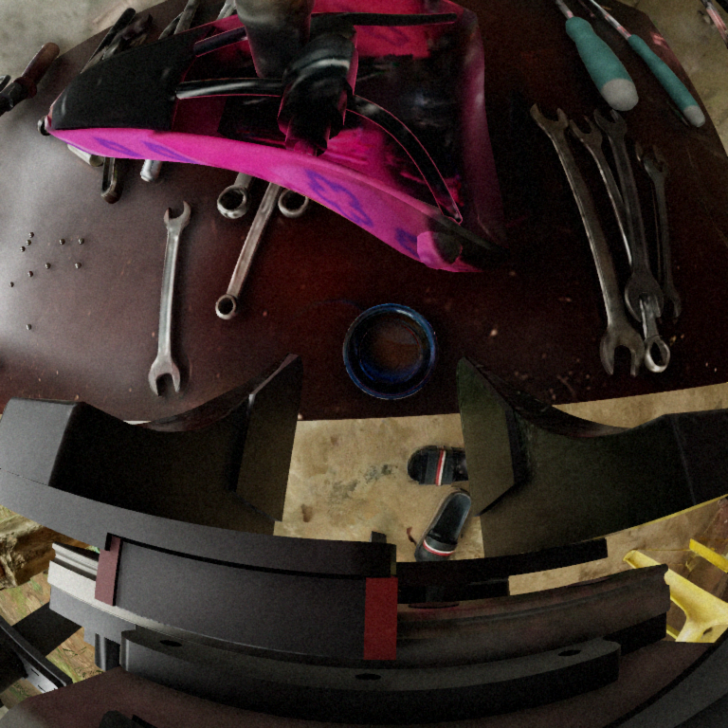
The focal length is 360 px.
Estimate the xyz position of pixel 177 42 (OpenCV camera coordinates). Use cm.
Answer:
(-7.5, -12.9, 8.7)

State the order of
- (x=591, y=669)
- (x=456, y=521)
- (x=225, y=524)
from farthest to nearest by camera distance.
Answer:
(x=456, y=521) > (x=225, y=524) > (x=591, y=669)

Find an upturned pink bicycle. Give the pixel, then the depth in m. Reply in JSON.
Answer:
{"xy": [305, 88], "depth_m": 0.084}

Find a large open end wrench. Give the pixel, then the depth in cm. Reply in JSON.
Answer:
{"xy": [578, 184], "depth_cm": 16.5}

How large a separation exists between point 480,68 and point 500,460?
0.544 ft

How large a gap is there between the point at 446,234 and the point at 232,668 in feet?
0.375

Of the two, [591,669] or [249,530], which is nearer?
[591,669]

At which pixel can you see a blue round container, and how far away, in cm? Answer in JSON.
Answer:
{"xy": [391, 357], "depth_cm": 16.9}

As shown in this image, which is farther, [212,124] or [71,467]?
[212,124]

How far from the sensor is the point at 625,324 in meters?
0.162

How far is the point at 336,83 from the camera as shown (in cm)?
8.7

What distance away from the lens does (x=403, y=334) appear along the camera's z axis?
0.169 metres

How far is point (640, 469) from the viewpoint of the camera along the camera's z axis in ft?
0.121

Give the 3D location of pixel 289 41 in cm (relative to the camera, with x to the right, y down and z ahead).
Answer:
(-2.3, -9.8, 7.5)

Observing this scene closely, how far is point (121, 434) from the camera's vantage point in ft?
0.144

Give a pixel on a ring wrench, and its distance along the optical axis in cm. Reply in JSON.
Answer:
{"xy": [254, 242], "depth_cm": 17.3}

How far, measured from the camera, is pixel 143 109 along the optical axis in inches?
3.45

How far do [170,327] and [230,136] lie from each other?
10.5cm

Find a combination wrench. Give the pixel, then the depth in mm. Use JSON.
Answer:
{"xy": [609, 185], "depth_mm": 164}

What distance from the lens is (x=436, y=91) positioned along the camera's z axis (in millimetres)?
149

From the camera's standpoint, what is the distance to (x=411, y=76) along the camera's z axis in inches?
5.78

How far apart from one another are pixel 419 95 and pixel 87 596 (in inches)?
8.60

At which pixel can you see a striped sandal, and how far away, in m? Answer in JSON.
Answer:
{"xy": [430, 459], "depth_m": 0.872}
